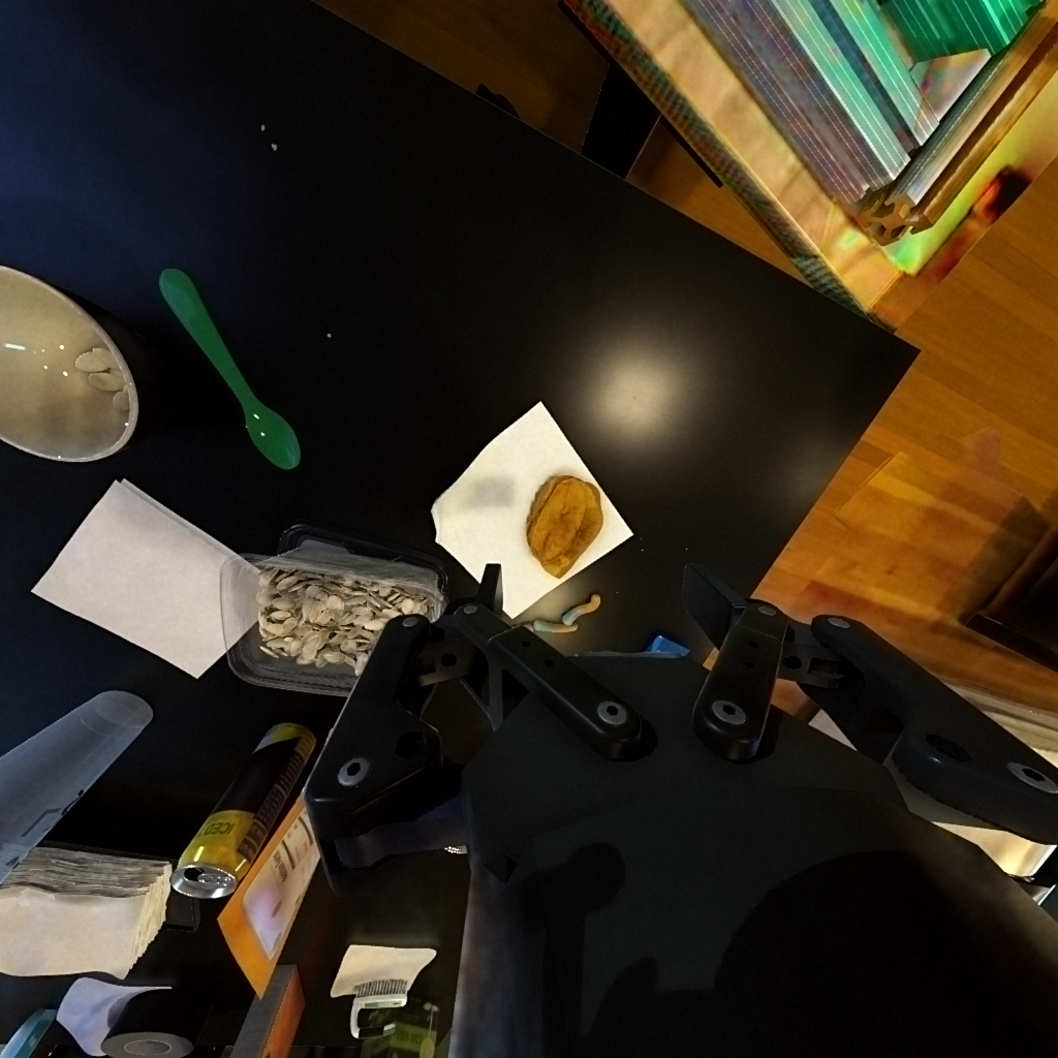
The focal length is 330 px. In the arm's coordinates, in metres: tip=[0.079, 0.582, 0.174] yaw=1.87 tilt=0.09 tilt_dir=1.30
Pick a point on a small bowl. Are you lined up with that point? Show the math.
Small bowl: pixel (61, 421)
Spot straight below the gripper: (548, 487)
Offset right in the image ~ -0.372 m
Offset up in the image ~ 0.067 m
Image right, in the arm's axes = (cos(yaw), sin(yaw)) = (cos(1.87), sin(1.87)) = (-0.295, 0.956)
Image up, in the arm's axes = (-sin(yaw), cos(yaw)) = (-0.956, -0.295)
Move = offset right * image right + offset up * image up = -0.372 * (-0.295, 0.956) + 0.067 * (-0.956, -0.295) = (0.046, -0.375) m
Goal = tip + move = (0.079, 0.582) + (0.046, -0.375) = (0.125, 0.207) m
Distance to move = sqrt(0.046**2 + (-0.375)**2) = 0.378 m
Lined up (within 0.02 m)? 0.378 >= 0.02, so no
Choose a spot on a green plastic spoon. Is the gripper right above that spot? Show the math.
Green plastic spoon: pixel (277, 435)
Spot straight below the gripper: (548, 487)
Offset right in the image ~ -0.241 m
Offset up in the image ~ 0.050 m
Image right, in the arm's axes = (cos(yaw), sin(yaw)) = (cos(1.87), sin(1.87)) = (-0.295, 0.956)
Image up, in the arm's axes = (-sin(yaw), cos(yaw)) = (-0.956, -0.295)
Move = offset right * image right + offset up * image up = -0.241 * (-0.295, 0.956) + 0.050 * (-0.956, -0.295) = (0.023, -0.245) m
Goal = tip + move = (0.079, 0.582) + (0.023, -0.245) = (0.102, 0.337) m
Distance to move = sqrt(0.023**2 + (-0.245)**2) = 0.246 m
Lined up (within 0.02 m)? 0.246 >= 0.02, so no
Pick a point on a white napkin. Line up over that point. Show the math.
White napkin: pixel (173, 591)
Spot straight below the gripper: (548, 487)
Offset right in the image ~ -0.385 m
Offset up in the image ~ -0.102 m
Image right, in the arm's axes = (cos(yaw), sin(yaw)) = (cos(1.87), sin(1.87)) = (-0.295, 0.956)
Image up, in the arm's axes = (-sin(yaw), cos(yaw)) = (-0.956, -0.295)
Move = offset right * image right + offset up * image up = -0.385 * (-0.295, 0.956) + (-0.102) * (-0.956, -0.295) = (0.211, -0.338) m
Goal = tip + move = (0.079, 0.582) + (0.211, -0.338) = (0.290, 0.244) m
Distance to move = sqrt(0.211**2 + (-0.338)**2) = 0.398 m
Lined up before the move (within 0.02 m)? 0.398 >= 0.02, so no
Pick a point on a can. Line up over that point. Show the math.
Can: pixel (247, 815)
Spot straight below the gripper: (548, 487)
Offset right in the image ~ -0.301 m
Offset up in the image ~ -0.292 m
Image right, in the arm's axes = (cos(yaw), sin(yaw)) = (cos(1.87), sin(1.87)) = (-0.295, 0.956)
Image up, in the arm's axes = (-sin(yaw), cos(yaw)) = (-0.956, -0.295)
Move = offset right * image right + offset up * image up = -0.301 * (-0.295, 0.956) + (-0.292) * (-0.956, -0.295) = (0.368, -0.202) m
Goal = tip + move = (0.079, 0.582) + (0.368, -0.202) = (0.447, 0.380) m
Distance to move = sqrt(0.368**2 + (-0.202)**2) = 0.420 m
Lined up before the move (within 0.02 m)? 0.420 >= 0.02, so no
